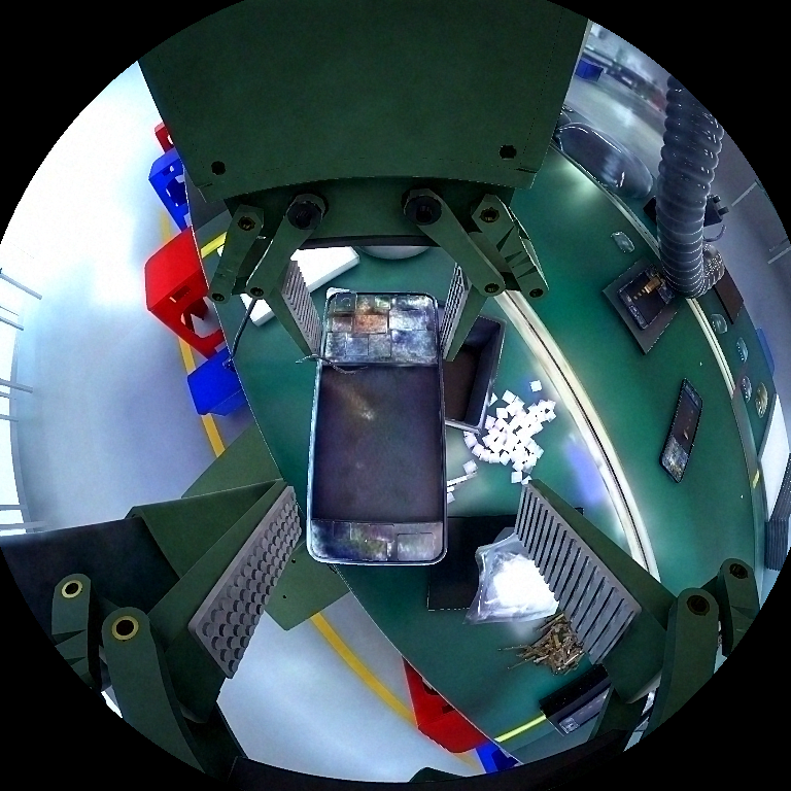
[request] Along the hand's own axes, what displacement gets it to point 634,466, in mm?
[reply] You'd move 337 millimeters right, 90 millimeters down and 186 millimeters forward.
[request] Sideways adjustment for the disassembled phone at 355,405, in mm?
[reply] Maybe 28 millimeters left.
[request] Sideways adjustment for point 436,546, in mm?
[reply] Maybe 16 millimeters right.
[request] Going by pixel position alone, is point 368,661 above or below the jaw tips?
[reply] In the camera image, point 368,661 is below the jaw tips.
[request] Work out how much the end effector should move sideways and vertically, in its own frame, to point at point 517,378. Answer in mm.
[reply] The in-plane displacement from the gripper axis to point 517,378 amounts to 144 millimeters right and 26 millimeters up.
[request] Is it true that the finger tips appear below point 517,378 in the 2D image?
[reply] Yes.
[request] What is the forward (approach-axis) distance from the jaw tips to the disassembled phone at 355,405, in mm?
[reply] 60 millimeters from the fingertips.
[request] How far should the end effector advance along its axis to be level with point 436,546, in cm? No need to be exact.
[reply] 2 centimeters from the fingertips.
